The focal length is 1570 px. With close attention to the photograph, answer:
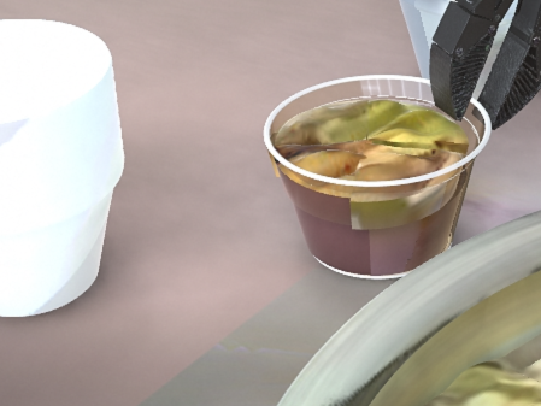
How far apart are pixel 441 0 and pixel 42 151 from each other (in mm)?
367

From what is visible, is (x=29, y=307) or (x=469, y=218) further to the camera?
(x=469, y=218)

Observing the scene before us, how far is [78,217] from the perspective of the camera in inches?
37.94

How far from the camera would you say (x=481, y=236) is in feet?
2.456

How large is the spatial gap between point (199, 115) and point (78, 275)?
0.261 meters

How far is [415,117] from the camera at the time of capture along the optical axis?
1031 millimetres

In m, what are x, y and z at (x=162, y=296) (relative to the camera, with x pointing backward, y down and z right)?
(-1.016, 0.061, -0.070)

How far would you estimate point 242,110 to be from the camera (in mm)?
1229

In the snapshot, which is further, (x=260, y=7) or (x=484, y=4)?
(x=260, y=7)

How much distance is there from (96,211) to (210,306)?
96 millimetres

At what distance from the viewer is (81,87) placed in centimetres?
101.3

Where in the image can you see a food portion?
[354,124]

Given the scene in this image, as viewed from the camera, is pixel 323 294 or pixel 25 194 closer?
pixel 25 194

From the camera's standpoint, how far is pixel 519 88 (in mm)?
1037

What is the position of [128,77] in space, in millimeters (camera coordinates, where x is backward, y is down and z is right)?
(-1290, -103, -117)

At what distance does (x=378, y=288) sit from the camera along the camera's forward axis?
3.309 feet

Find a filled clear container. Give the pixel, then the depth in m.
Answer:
[386,88], 1.072 m

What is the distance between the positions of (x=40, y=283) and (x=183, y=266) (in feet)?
0.348

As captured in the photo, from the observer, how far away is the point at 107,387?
93.8 cm
